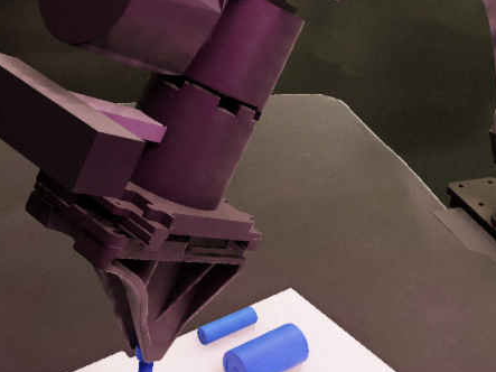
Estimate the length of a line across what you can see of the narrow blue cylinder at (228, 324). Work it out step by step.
Real size ≈ 5.1 cm
Opposite edges: (198, 338), (256, 312)
Size in the image = √((256 − 198)² + (338 − 312)²) = 64 px
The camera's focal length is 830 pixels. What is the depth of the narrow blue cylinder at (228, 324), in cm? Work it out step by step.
Distance = focal length × real size / size in the image = 830 × 5.1 / 64 = 66.1 cm
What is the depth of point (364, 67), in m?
1.683
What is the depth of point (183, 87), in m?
0.381
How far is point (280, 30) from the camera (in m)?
0.386
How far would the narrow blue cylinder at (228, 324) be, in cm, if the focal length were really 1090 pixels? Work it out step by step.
Distance = focal length × real size / size in the image = 1090 × 5.1 / 64 = 86.9 cm
